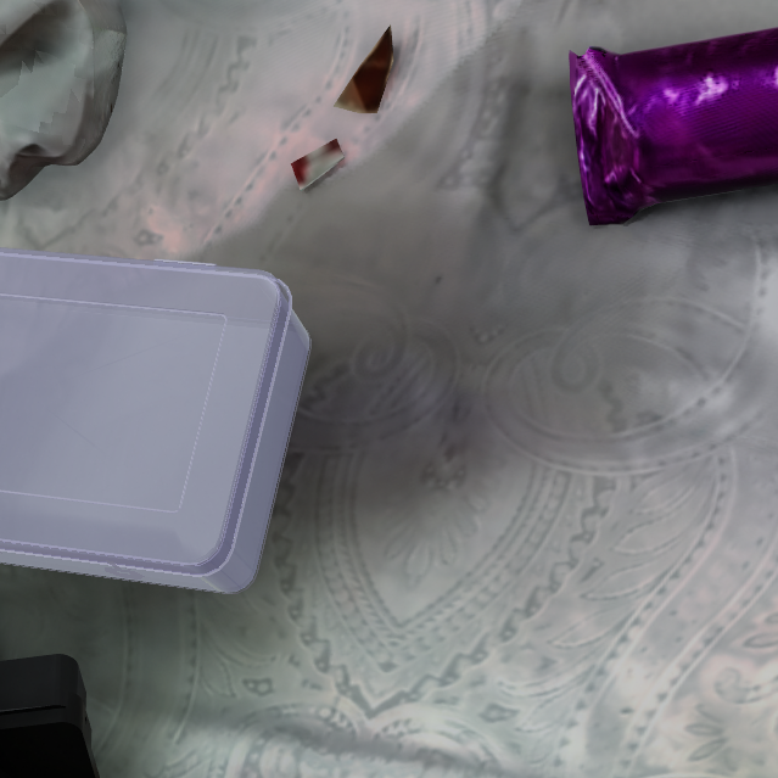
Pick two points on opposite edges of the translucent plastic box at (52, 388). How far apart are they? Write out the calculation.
Real size ≈ 10.2 cm
Endpoints: (29, 566), (70, 253)
Apparent size = √((70 - 29)² + (566 - 253)²) = 316 px
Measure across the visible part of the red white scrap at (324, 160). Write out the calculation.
Real size ≈ 1.8 cm
Endpoints: (296, 177), (342, 150)
Apparent size = √((342 - 296)² + (177 - 150)²) = 53 px
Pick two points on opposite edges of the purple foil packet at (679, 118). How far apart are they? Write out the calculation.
Real size ≈ 5.0 cm
Endpoints: (672, 43), (688, 198)
Apparent size = √((688 - 672)² + (198 - 43)²) = 156 px
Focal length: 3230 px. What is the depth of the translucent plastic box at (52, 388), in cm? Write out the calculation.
Distance = focal length × real size / apparent size = 3230 × 10.2 / 316 = 104.3 cm
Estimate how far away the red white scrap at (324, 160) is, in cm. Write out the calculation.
Distance = focal length × real size / apparent size = 3230 × 1.8 / 53 = 109.7 cm
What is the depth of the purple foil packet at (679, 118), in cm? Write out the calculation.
Distance = focal length × real size / apparent size = 3230 × 5.0 / 156 = 103.5 cm
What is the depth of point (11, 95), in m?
1.090
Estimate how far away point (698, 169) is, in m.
1.005
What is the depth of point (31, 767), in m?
0.973
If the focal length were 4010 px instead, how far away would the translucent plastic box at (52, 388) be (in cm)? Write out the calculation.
Distance = focal length × real size / apparent size = 4010 × 10.2 / 316 = 129.4 cm
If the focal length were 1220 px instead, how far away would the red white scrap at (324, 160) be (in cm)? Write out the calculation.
Distance = focal length × real size / apparent size = 1220 × 1.8 / 53 = 41.4 cm
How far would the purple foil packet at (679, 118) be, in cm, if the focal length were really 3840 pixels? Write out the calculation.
Distance = focal length × real size / apparent size = 3840 × 5.0 / 156 = 123.1 cm
